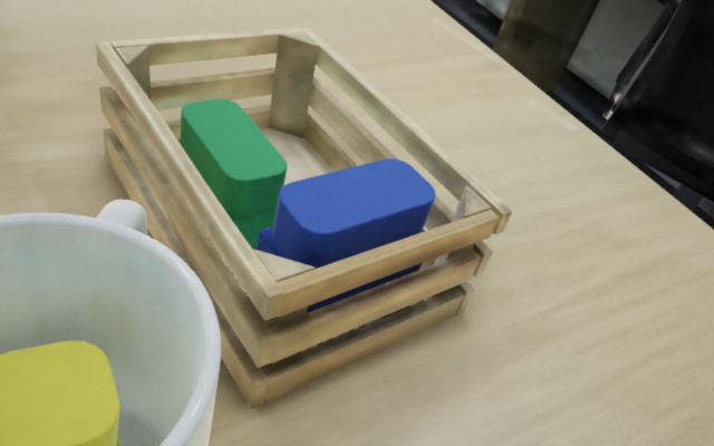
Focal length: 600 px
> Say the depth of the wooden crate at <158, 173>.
24.1 cm
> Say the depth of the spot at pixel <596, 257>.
32.7 cm
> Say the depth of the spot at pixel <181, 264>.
13.9 cm
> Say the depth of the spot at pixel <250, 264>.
18.6 cm
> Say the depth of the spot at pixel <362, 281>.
20.4 cm
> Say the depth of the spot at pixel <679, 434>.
25.0 cm
